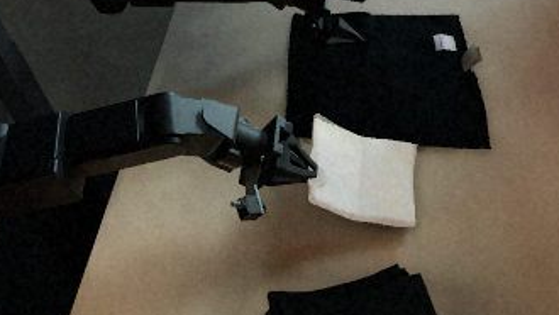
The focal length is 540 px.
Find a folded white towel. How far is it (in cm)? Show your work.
Pixel: (365, 171)
Edges: (316, 164), (413, 178)
Apparent span = sqrt((413 - 316)**2 + (178 - 164)**2) = 98 px
Real span ~ 14.9 cm
Distance = focal length * real span / apparent span = 540 * 14.9 / 98 = 82.1 cm
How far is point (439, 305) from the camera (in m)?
0.679
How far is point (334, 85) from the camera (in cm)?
94.6
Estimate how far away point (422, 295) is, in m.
0.591
